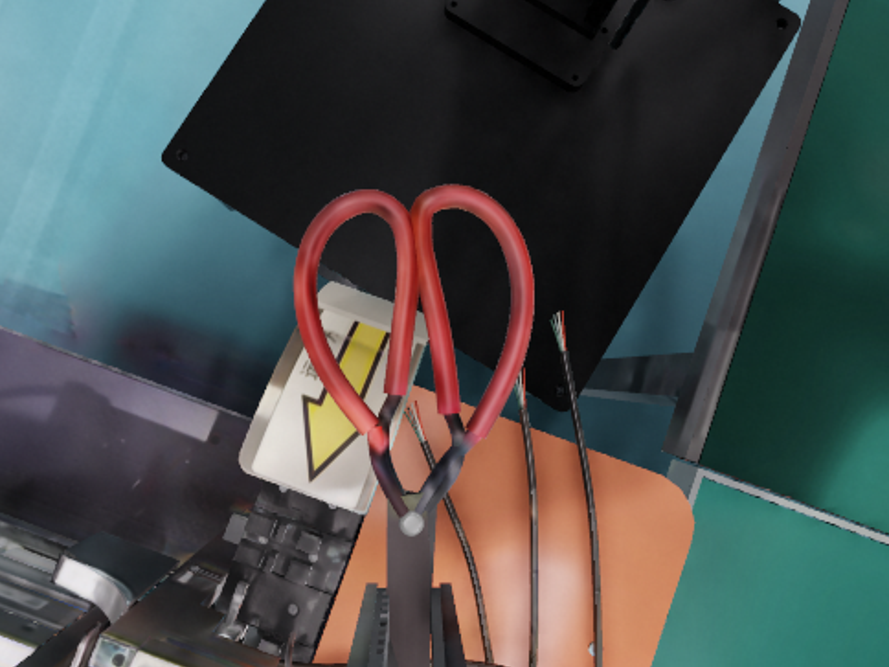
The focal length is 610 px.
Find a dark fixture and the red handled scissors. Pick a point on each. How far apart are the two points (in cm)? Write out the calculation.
Dark fixture: pixel (315, 559), depth ≈ 28.4 cm
Red handled scissors: pixel (403, 506), depth ≈ 18.7 cm
Gap across the image ≈ 6.8 cm
Depth gap = 28.4 − 18.7 = 9.7 cm
Straight-line distance = √(gap across the image² + depth gap²) = √(6.8² + 9.7²) = 11.8 cm
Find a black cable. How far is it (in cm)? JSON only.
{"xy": [599, 633], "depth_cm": 28.2}
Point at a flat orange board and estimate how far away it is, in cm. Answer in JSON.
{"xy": [658, 511], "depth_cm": 29.1}
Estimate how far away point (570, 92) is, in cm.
64.9
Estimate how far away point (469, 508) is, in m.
0.289
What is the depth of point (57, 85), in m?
0.976
